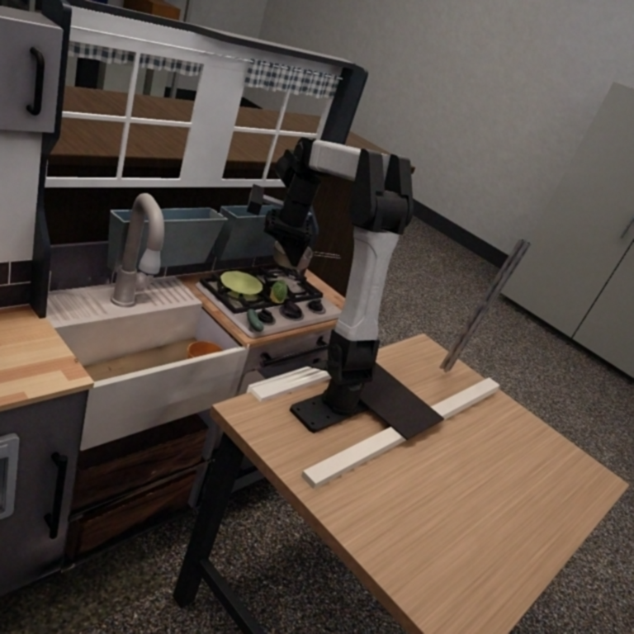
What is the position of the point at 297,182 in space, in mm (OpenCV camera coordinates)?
(-39, -273, 1191)

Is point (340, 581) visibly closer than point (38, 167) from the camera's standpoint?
No

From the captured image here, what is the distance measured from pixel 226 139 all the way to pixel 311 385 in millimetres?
536

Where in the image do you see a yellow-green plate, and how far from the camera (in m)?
(253, 286), 1.331 m

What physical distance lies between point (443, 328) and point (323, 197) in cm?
122.2

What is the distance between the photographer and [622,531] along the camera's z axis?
6.286 ft

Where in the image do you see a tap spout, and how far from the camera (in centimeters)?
(152, 210), 101.3 centimeters

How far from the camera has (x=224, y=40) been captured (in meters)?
1.060

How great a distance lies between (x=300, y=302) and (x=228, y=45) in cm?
56.9

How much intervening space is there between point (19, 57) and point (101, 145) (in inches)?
17.08

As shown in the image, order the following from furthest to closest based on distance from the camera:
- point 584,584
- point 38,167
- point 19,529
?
point 584,584
point 19,529
point 38,167

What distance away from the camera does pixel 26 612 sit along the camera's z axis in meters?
1.146

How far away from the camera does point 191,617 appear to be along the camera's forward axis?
1238mm

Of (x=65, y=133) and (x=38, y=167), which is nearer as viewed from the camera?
(x=38, y=167)

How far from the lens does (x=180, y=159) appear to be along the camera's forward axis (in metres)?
1.329

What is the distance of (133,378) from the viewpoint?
102.8 cm

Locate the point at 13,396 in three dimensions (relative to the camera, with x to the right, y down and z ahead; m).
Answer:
(-0.458, 0.120, 0.889)

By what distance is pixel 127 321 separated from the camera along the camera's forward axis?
3.814 feet

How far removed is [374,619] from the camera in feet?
4.486
